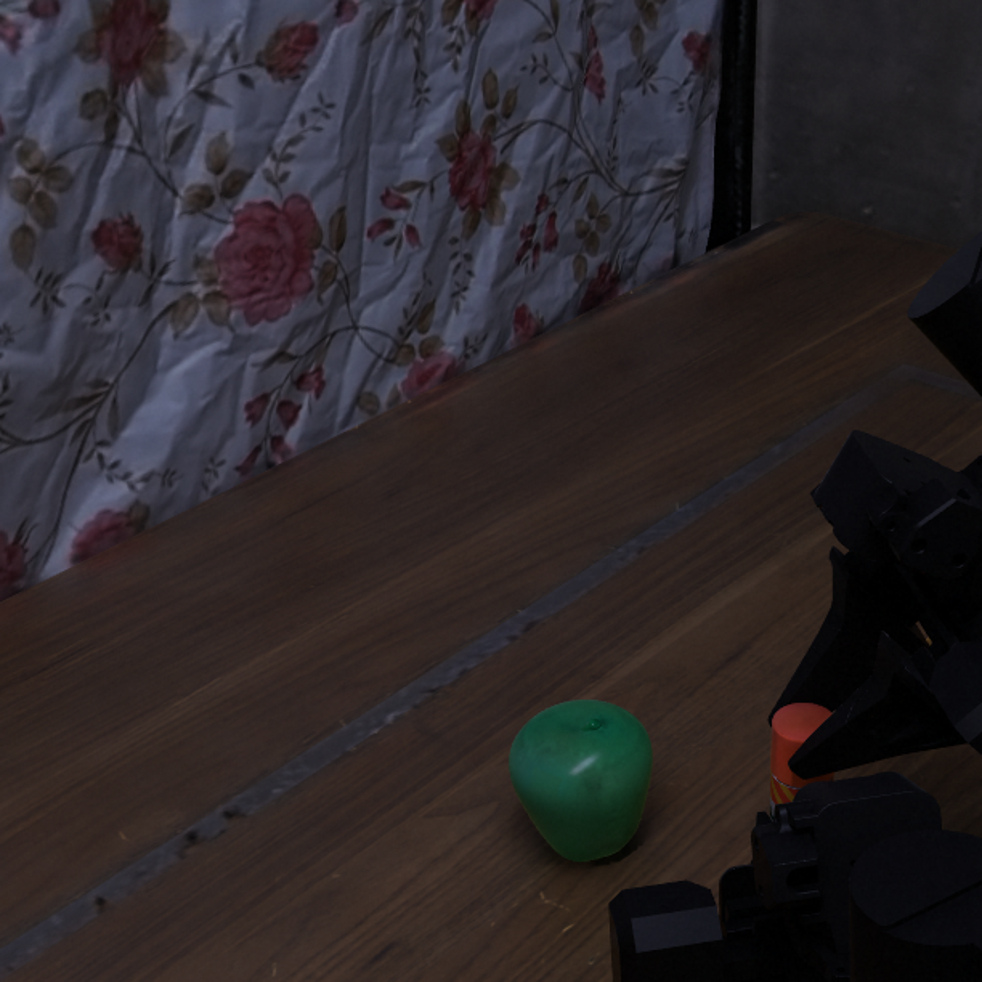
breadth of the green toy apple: 6.8 cm
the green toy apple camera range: 82.3 cm
